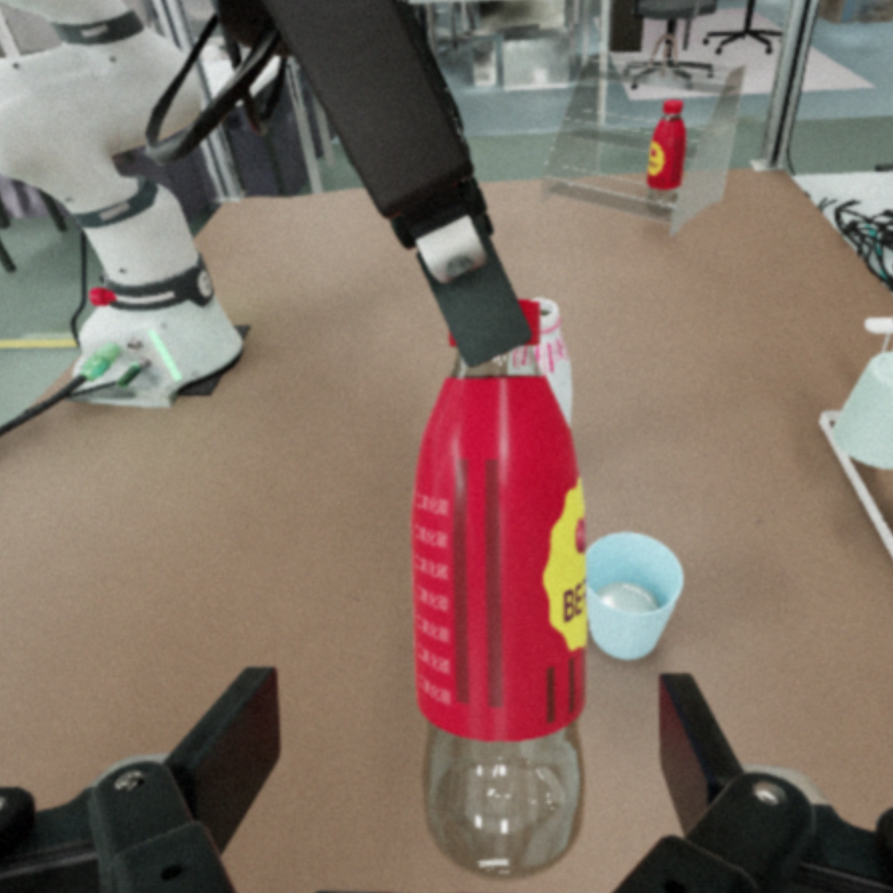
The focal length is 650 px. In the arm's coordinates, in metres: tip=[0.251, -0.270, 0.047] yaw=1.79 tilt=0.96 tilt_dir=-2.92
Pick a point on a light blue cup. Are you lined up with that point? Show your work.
Light blue cup: pixel (626, 620)
Spot straight below the gripper: (482, 782)
Error right in the image ≈ 0.089 m
Error up in the image ≈ 0.195 m
Image right, in the arm's axes = (cos(yaw), sin(yaw)) = (cos(1.79), sin(1.79)) = (-0.217, 0.976)
Image up, in the arm's axes = (-sin(yaw), cos(yaw)) = (-0.976, -0.217)
Move = error right × image right + error up × image up = 0.089 × (-0.217, 0.976) + 0.195 × (-0.976, -0.217) = (-0.210, 0.045) m
Goal = tip + move = (0.251, -0.270) + (-0.210, 0.045) = (0.041, -0.225) m
Distance to move = √((-0.210)² + 0.045²) = 0.215 m
Lined up (within 0.02 m)? 0.215 ≥ 0.02, so no
